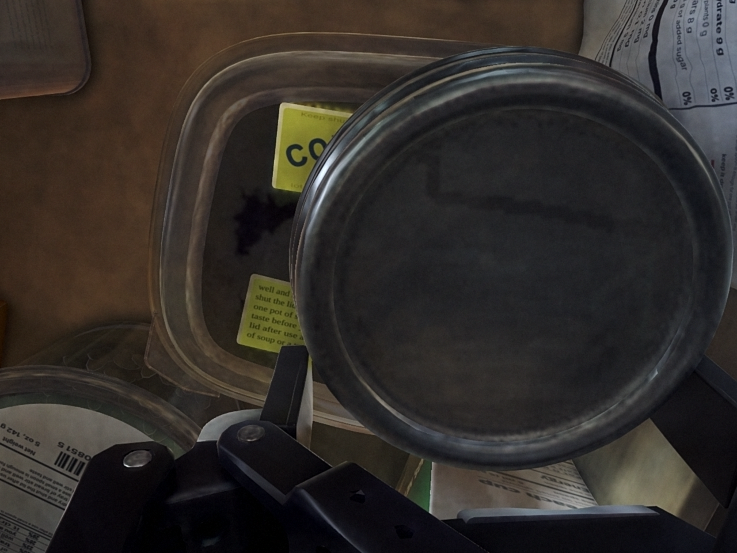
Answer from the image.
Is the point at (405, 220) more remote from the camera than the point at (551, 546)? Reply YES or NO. YES
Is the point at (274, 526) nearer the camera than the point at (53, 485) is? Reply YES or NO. YES
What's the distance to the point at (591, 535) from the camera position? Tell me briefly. Maybe 3.5 in.
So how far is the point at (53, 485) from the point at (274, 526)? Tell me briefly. Looks like 4.9 in.
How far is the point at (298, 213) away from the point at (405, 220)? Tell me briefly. My estimate is 0.9 in.
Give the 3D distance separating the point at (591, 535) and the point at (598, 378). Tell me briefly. It's about 1.8 in.
